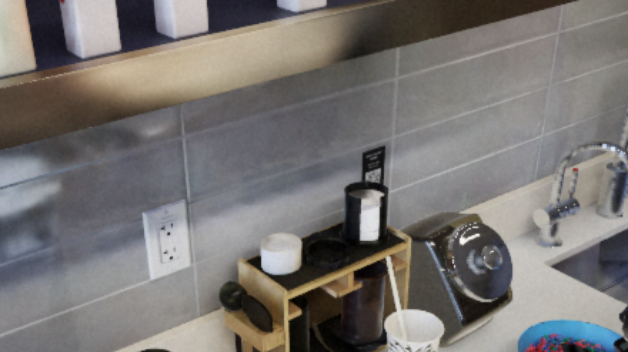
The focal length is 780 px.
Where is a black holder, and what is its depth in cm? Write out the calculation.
Location: (371, 204)
Edges: (364, 181), (364, 247)
Apparent size = 247 - 181 = 66 px
True size ≈ 10.9 cm
Depth = focal length × true size / apparent size = 780 × 10.9 / 66 = 128.8 cm
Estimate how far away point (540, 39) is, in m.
1.42
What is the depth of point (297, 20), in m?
0.69
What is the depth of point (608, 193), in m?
1.63
